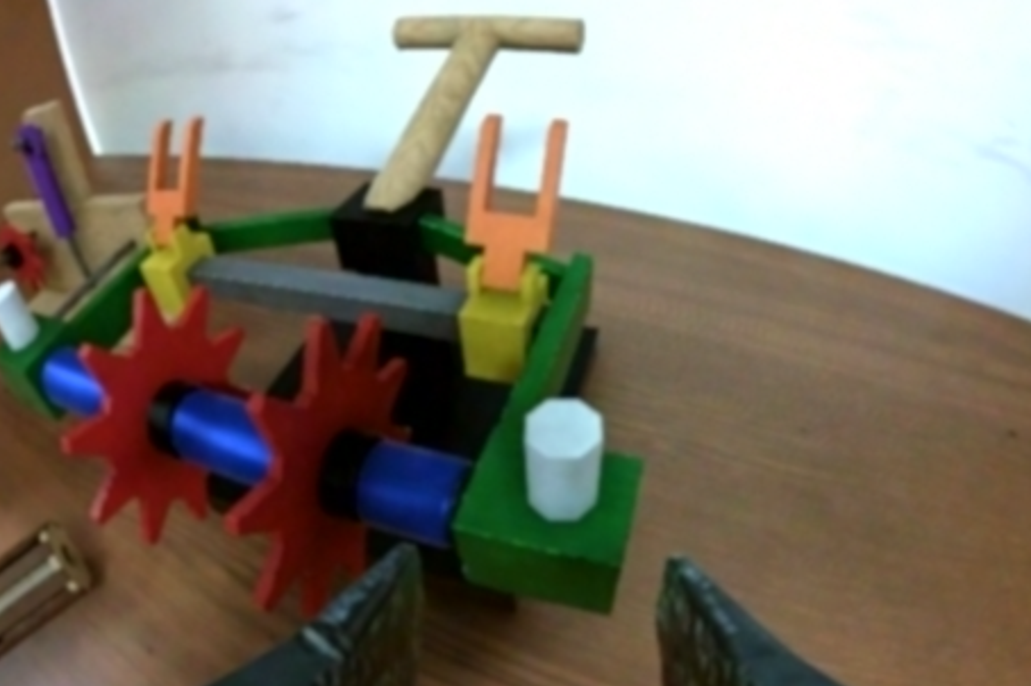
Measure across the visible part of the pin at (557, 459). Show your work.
True size ≈ 1.3 cm
Edge pixels: (526, 459), (598, 459)
Apparent size = 598 - 526 = 72 px
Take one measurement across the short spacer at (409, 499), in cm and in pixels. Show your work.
True size ≈ 2.1 cm
Edge pixels: (400, 535), (422, 449)
Apparent size = √((422 - 400)² + (535 - 449)²) = 89 px
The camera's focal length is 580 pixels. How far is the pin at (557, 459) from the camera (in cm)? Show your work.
Depth = focal length · true size / apparent size = 580 · 1.3 / 72 = 10.5 cm
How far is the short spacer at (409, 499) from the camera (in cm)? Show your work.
Depth = focal length · true size / apparent size = 580 · 2.1 / 89 = 13.7 cm
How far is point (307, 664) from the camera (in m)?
0.053
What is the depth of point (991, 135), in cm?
33.1
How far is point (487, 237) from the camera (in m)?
0.165
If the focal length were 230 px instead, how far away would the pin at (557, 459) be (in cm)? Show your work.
Depth = focal length · true size / apparent size = 230 · 1.3 / 72 = 4.2 cm
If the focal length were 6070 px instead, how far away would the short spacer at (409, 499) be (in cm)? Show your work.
Depth = focal length · true size / apparent size = 6070 · 2.1 / 89 = 143.2 cm
